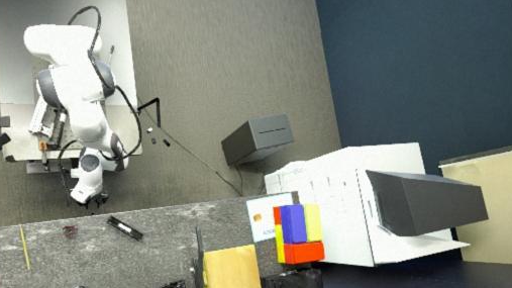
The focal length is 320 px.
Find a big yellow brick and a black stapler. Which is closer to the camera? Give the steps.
Big yellow brick: at (310, 222), depth ≈ 161.5 cm
Black stapler: at (120, 225), depth ≈ 136.8 cm
Comparison: 136.8 < 161.5
Closer to the camera: black stapler
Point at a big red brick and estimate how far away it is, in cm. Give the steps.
Location: (296, 250)
Edges: (283, 254), (324, 250)
Apparent span = sqrt((324 - 283)^2 + (254 - 250)^2) = 41 px
Real span ≈ 20.6 cm
Distance = focal length * real span / apparent span = 320 * 20.6 / 41 = 160.8 cm
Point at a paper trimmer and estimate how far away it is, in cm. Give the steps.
Location: (217, 274)
Edges: (194, 284), (258, 272)
Apparent span = sqrt((258 - 194)^2 + (284 - 272)^2) = 65 px
Real span ≈ 32.1 cm
Distance = focal length * real span / apparent span = 320 * 32.1 / 65 = 158.0 cm
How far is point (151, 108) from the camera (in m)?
2.47
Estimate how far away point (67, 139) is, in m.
1.48
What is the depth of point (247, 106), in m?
2.80
